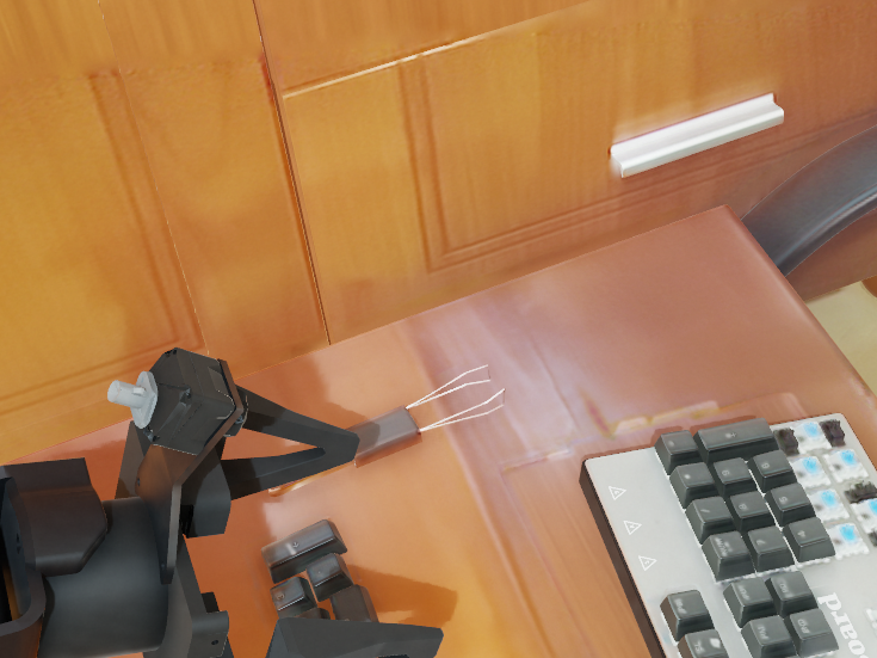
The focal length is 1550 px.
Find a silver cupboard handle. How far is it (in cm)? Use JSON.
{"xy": [655, 157], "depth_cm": 89.7}
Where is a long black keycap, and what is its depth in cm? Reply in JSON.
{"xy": [277, 563], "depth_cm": 71.9}
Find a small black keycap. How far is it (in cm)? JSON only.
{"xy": [323, 578], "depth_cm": 71.1}
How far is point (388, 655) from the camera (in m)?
0.573
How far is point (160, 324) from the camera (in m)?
0.862
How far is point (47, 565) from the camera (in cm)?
53.4
